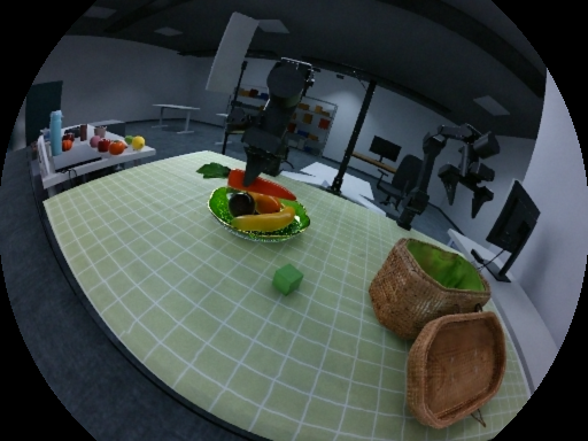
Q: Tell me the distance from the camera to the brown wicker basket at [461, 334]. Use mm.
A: about 218 millimetres
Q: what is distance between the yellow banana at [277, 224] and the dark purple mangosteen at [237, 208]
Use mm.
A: about 95 millimetres
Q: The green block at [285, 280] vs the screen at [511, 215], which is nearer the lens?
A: the green block
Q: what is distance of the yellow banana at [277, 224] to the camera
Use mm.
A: about 449 millimetres
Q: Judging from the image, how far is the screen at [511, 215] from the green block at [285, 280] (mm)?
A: about 1022 millimetres
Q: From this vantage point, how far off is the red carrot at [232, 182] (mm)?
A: about 368 millimetres
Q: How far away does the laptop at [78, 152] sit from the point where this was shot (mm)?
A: about 529 millimetres
